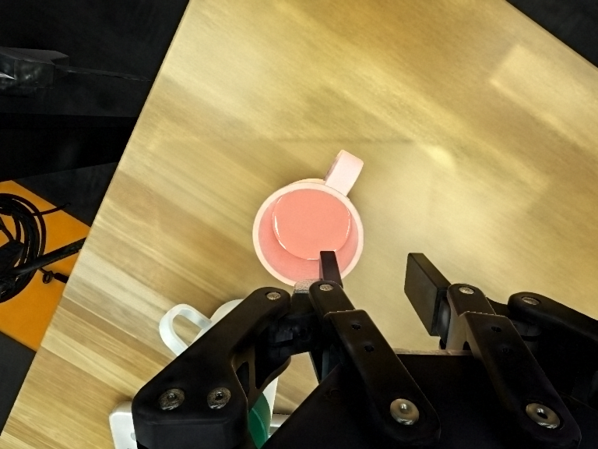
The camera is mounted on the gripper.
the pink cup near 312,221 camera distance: 21.7 cm
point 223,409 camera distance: 6.6 cm
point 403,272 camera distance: 25.7 cm
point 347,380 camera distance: 7.8 cm
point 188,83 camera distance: 23.4 cm
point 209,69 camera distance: 23.0 cm
